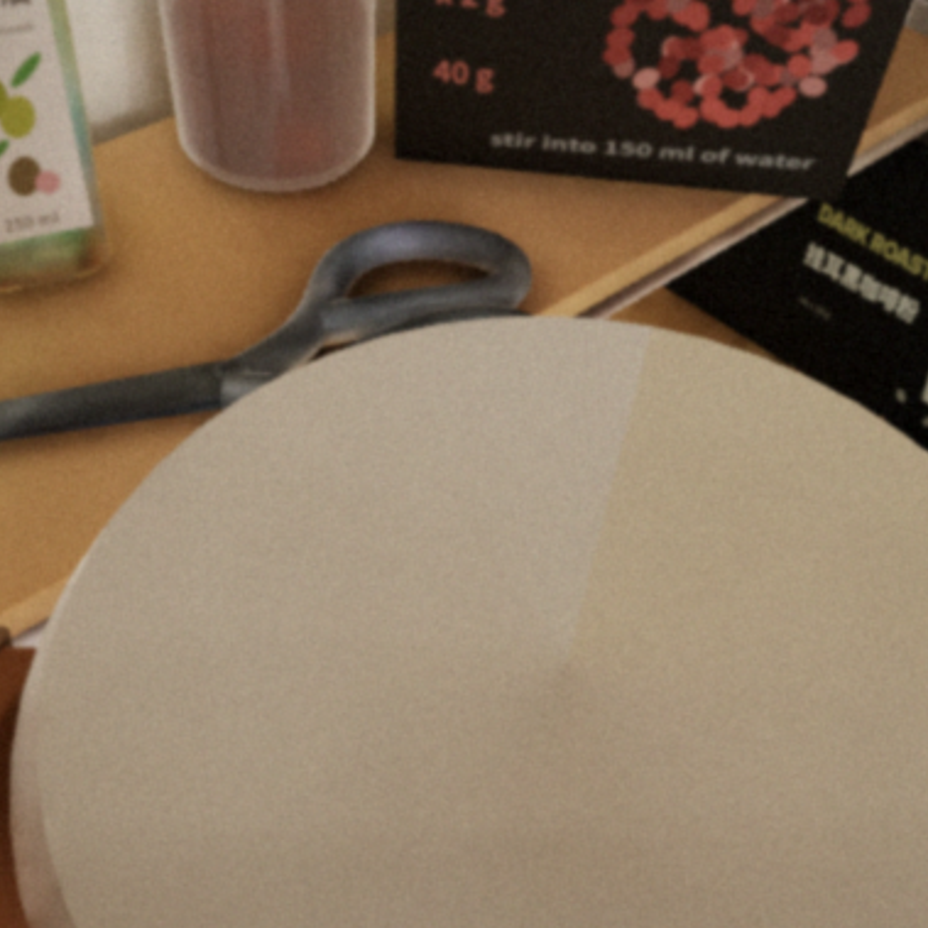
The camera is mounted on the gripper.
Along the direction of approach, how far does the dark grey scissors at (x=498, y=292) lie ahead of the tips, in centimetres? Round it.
The gripper's remaining advance to be level with the dark grey scissors at (x=498, y=292) is 29 centimetres.
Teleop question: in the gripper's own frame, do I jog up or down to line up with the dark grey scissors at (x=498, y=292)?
In the gripper frame, the vertical direction toward the dark grey scissors at (x=498, y=292) is down.
